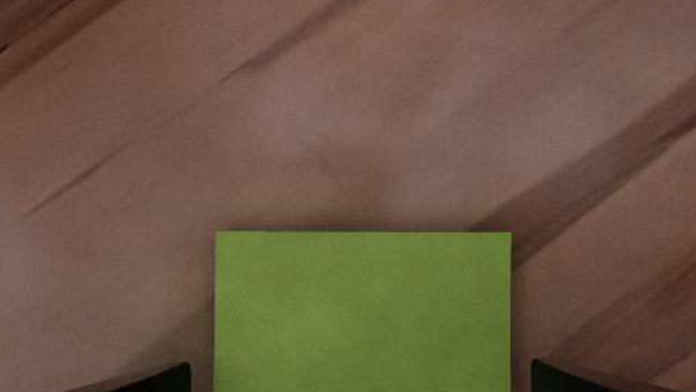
(1) Guess how far the point at x=344, y=385 is from the lens. Give it in millimeters. Answer in a sentence.
Solution: It's about 99mm away.
(2) Depth reading at the point at x=113, y=293 in millimeters? Answer in a sentence.
Solution: The depth is 106mm.
(3) need distance the point at x=473, y=256 to the point at x=344, y=385
Give it in millimeters. Tell me briefly.
Solution: roughly 46mm
(4) what depth is the point at x=431, y=315 at
Give it in millimeters. Tell me briefly.
Solution: Close to 100mm.
(5) Quick one: depth of the point at x=431, y=21 in millimeters? Tell me briefly.
Solution: 108mm or so.
